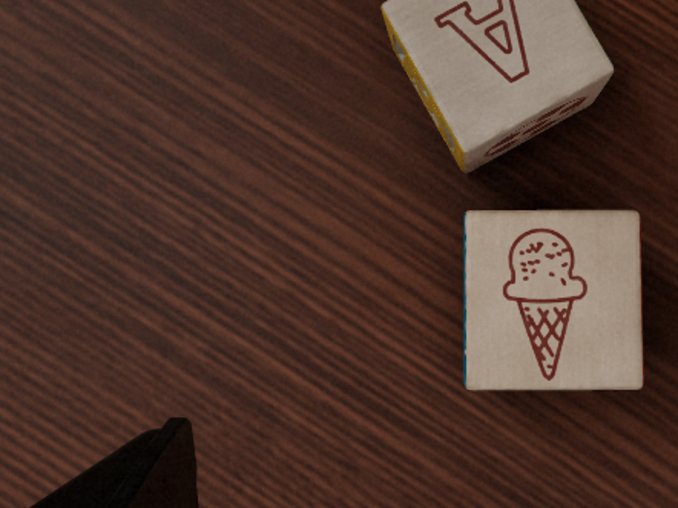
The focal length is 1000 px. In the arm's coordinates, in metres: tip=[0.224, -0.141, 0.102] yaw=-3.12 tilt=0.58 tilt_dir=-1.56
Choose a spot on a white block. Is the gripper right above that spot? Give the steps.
White block: pixel (585, 290)
Where the gripper would land: (468, 387)
Error right in the picture ~ 0.018 m
Error up in the picture ~ 0.021 m
Picture right, in the arm's axes = (cos(yaw), sin(yaw)) = (cos(-3.12), sin(-3.12)) = (-1.000, -0.022)
Picture up, in the arm's axes = (-sin(yaw), cos(yaw)) = (0.022, -1.000)
Move = error right * picture right + error up * picture up = 0.018 * (-1.000, -0.022) + 0.021 * (0.022, -1.000) = (-0.018, -0.021) m
New position = tip + move = (0.224, -0.141) + (-0.018, -0.021) = (0.206, -0.162) m
Distance to move = sqrt((-0.018)**2 + (-0.021)**2) = 0.028 m
Lined up (within 0.02 m)? 0.028 >= 0.02, so no
